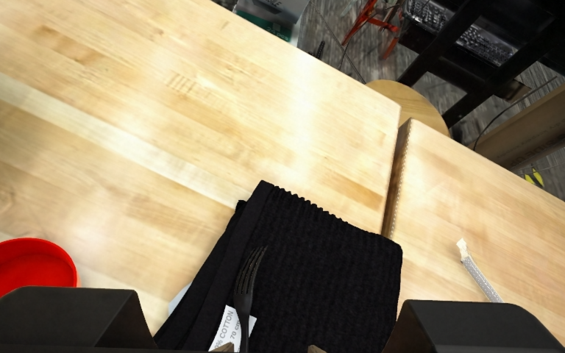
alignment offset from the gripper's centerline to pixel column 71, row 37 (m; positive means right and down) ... (-0.238, -0.141)
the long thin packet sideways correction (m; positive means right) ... +0.234
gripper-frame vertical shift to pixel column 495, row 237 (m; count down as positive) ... +0.115
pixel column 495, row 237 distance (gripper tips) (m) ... 0.427
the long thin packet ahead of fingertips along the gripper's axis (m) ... 0.221
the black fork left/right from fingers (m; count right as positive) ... -0.024
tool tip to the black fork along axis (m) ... 0.092
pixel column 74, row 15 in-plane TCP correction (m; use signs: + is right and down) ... (-0.244, -0.165)
